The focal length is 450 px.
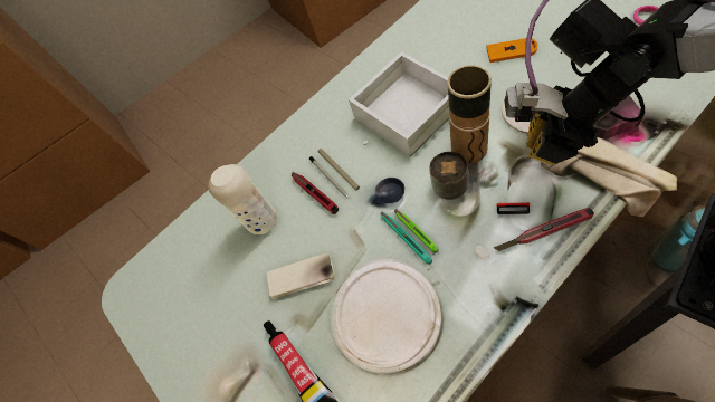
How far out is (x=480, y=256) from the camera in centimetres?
74.5

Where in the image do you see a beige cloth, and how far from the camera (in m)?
(619, 178), 0.746 m

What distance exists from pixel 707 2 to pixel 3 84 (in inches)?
76.42

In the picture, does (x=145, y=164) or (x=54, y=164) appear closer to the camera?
(x=54, y=164)

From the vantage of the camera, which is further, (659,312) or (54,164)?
(54,164)

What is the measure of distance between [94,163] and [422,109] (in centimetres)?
164.9

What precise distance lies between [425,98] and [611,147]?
358 mm

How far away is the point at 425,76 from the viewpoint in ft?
3.024

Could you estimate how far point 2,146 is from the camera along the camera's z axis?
1.680 metres

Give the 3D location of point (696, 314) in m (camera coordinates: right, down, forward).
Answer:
(0.484, 0.162, 0.637)

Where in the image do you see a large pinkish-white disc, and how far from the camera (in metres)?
(392, 328), 0.715 metres

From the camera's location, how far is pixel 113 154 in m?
1.980

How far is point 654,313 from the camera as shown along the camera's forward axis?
87.5 centimetres

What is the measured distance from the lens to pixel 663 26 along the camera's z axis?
0.476 meters

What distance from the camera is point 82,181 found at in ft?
6.460

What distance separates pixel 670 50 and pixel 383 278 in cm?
49.9

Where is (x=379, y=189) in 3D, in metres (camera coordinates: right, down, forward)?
(0.041, -0.022, 0.849)

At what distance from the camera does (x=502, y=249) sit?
74.0cm

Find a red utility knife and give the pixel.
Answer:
(575,220)

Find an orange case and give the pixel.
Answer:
(515, 48)

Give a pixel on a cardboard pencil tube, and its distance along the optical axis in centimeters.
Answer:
(473, 105), 69.8 centimeters

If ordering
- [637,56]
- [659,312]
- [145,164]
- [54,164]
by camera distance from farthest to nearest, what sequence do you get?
[145,164]
[54,164]
[659,312]
[637,56]

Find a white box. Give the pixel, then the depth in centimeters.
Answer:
(417, 99), 93.1 centimeters
